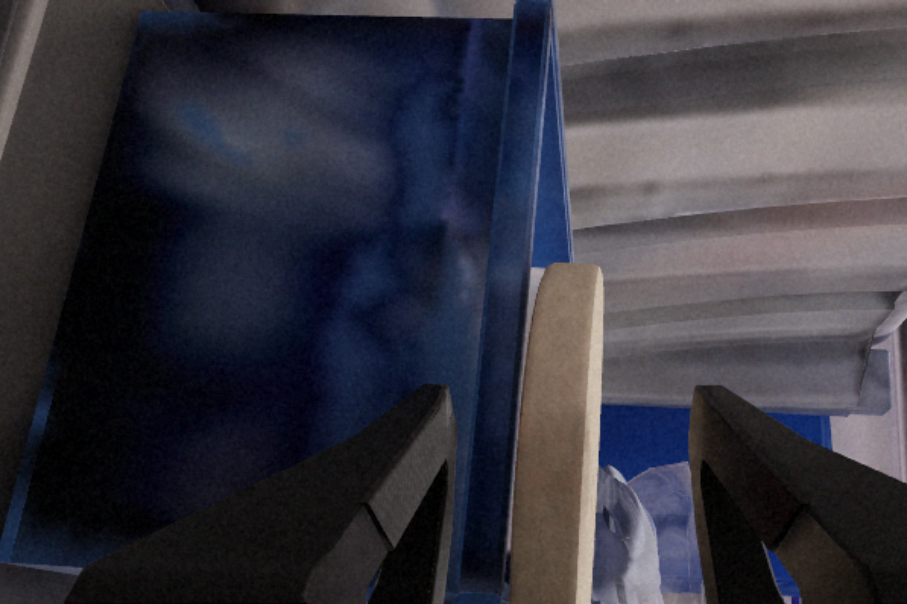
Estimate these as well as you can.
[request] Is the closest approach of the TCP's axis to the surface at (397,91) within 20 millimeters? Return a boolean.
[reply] False
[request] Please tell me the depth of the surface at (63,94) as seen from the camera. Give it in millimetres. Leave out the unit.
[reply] 187
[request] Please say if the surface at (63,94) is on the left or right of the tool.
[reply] left
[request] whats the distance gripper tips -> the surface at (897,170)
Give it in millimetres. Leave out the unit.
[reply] 284
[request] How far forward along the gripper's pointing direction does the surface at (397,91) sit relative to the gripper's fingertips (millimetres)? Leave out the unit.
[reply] 81
